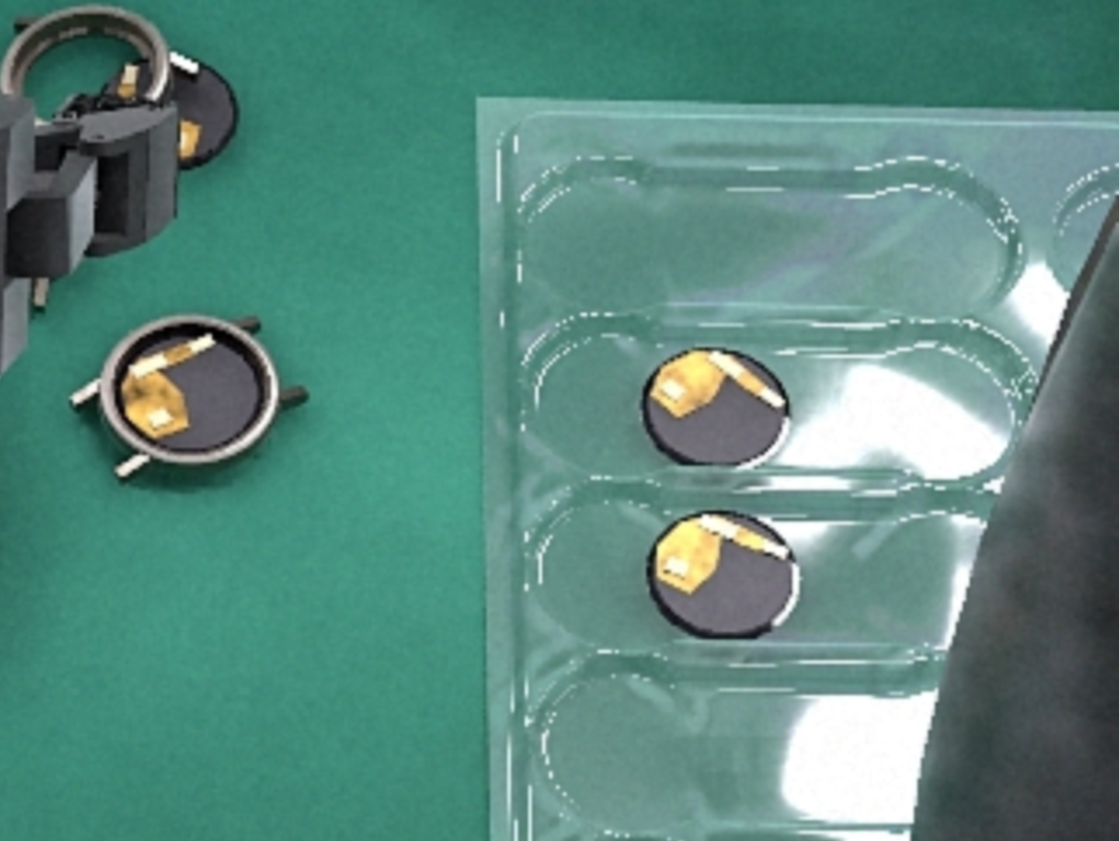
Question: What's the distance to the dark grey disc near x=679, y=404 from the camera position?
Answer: Approximately 4.0 ft.

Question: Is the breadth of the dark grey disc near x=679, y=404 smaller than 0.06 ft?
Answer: No.

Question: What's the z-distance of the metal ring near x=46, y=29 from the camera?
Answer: Approximately 4.3 ft.

